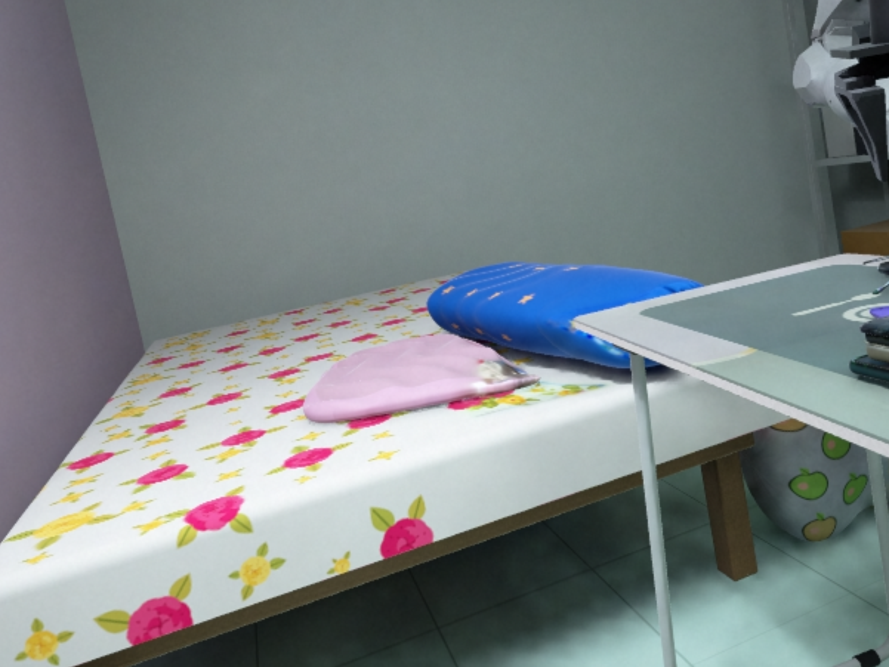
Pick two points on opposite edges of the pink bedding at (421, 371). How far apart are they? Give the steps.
Actual span ≈ 33.0 cm
Endpoints: (309, 392), (502, 357)
Span in pixels = √((502 − 309)² + (392 − 357)²) = 196 px
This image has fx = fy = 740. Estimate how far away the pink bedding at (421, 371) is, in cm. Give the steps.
Distance = focal length × actual span ÷ span in pixels = 740 × 33.0 ÷ 196 = 124.6 cm
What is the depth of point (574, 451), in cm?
103.6
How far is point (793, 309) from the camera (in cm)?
74.7
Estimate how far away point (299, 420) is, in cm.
122.7
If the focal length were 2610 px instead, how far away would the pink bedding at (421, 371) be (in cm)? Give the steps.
Distance = focal length × actual span ÷ span in pixels = 2610 × 33.0 ÷ 196 = 439.4 cm
